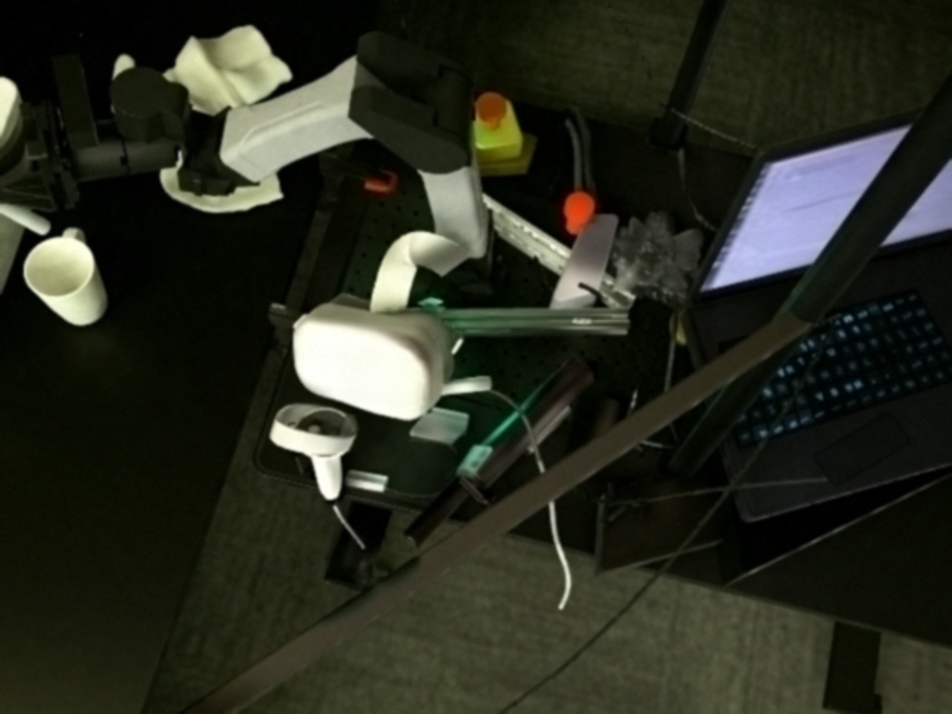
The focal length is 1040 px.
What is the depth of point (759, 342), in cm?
82.3
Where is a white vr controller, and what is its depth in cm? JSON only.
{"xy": [329, 430], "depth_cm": 113.1}
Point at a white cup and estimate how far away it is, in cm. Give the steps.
Position in the image: (63, 284)
Endpoints: (46, 240), (88, 324)
Size in the image = √((88 − 46)² + (324 − 240)²) = 94 px
Actual size ≈ 12.2 cm
Depth = focal length × actual size / size in the image = 1040 × 12.2 / 94 = 135.0 cm
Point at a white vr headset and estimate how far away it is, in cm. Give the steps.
Position in the image: (336, 338)
Endpoints: (293, 346), (443, 320)
Size in the image = √((443 − 293)² + (346 − 320)²) = 152 px
Actual size ≈ 16.3 cm
Depth = focal length × actual size / size in the image = 1040 × 16.3 / 152 = 111.5 cm
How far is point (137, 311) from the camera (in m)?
1.35
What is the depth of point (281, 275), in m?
1.38
